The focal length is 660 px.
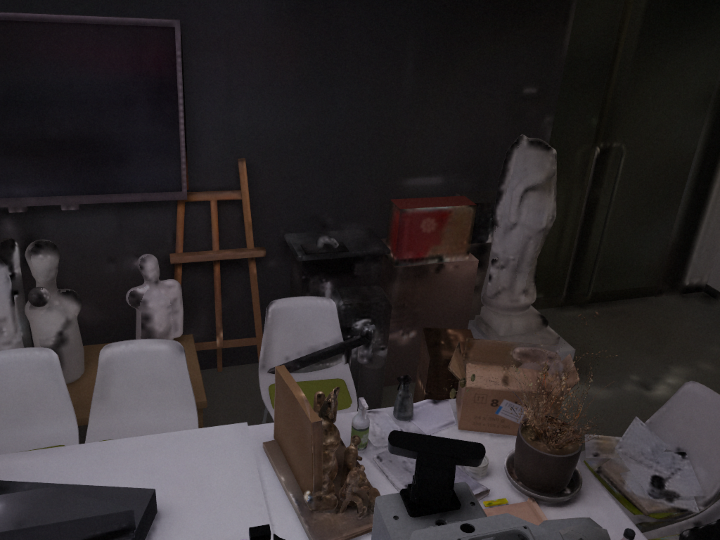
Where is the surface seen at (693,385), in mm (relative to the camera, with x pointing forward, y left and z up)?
(2976, -1498, -519)

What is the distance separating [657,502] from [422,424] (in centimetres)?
101.4

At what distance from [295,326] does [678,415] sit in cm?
187.2

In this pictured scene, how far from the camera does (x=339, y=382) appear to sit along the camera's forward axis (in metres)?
3.366

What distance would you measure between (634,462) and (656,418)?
28.2cm

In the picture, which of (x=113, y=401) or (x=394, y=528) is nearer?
(x=394, y=528)

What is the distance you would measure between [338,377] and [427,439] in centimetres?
224.8

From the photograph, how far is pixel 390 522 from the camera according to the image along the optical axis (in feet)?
3.766

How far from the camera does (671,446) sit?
3.010 m

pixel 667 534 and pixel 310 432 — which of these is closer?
pixel 310 432

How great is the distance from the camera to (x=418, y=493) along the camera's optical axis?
1.153 metres

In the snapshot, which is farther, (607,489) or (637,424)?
(637,424)

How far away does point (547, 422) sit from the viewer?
2.275 metres

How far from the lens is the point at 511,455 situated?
252.2 centimetres

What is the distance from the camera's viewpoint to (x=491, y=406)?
2.623 m

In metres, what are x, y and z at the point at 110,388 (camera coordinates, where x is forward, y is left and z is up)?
(2.959, 1.116, -0.529)

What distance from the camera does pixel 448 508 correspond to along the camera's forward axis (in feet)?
3.850
